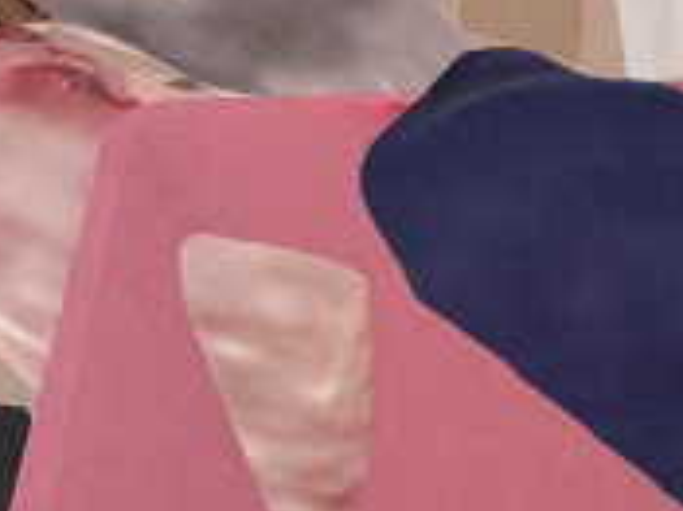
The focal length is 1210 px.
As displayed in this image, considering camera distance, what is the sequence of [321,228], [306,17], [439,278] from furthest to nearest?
[306,17] → [321,228] → [439,278]

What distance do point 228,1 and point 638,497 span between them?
39.4 cm

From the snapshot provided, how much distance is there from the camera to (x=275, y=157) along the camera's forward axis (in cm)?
59.8

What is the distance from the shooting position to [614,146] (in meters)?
0.499

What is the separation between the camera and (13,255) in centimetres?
63.4

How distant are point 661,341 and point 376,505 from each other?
0.321 meters

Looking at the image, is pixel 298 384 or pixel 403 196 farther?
pixel 298 384

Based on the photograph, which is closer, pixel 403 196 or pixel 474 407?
pixel 403 196

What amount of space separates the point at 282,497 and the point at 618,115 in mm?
358

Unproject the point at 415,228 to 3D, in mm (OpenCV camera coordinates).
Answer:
(31, -11, 497)

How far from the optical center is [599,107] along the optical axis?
0.506 meters

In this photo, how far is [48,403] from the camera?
474 millimetres

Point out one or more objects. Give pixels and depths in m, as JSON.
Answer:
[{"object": "navy fabric", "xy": [591, 228], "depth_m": 0.487}]

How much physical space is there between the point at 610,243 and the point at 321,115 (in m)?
0.165

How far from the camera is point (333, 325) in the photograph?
642mm

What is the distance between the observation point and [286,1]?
2.212 ft

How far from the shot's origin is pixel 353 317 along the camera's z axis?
0.652m

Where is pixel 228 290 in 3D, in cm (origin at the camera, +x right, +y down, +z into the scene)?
(-5.6, 1.8, 62.6)
